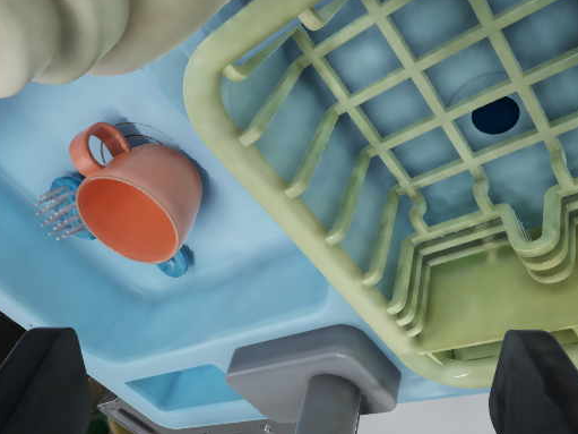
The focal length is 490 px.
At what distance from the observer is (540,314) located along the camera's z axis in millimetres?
185

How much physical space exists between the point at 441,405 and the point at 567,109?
1.042 feet

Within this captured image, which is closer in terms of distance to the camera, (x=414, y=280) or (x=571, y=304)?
(x=571, y=304)

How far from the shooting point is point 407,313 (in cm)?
20.5

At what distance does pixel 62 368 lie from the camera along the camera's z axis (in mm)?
82

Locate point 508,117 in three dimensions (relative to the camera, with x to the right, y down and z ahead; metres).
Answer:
(0.090, -0.041, 0.200)

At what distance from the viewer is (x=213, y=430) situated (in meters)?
0.545

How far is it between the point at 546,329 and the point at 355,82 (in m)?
0.122

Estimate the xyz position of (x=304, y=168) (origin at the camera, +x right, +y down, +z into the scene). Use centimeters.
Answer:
(0.6, -1.8, 17.9)

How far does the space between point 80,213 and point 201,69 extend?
14.3cm

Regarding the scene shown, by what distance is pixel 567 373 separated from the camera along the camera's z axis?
0.073 m

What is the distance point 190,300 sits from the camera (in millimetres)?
323

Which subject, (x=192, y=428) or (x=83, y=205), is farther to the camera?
(x=192, y=428)

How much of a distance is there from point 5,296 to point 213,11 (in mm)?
290

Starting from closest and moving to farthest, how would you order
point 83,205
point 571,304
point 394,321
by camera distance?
point 571,304 → point 394,321 → point 83,205

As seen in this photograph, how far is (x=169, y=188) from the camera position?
0.239m

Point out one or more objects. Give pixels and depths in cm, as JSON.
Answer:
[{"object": "yellow green drainer basket", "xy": [500, 281], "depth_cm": 20.5}, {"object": "grey toy faucet", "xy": [281, 386], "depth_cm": 24.6}, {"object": "blue utensil", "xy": [66, 197], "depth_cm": 29.2}, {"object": "orange cup", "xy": [138, 187], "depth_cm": 22.9}]

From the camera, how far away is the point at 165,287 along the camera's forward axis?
34.9 cm
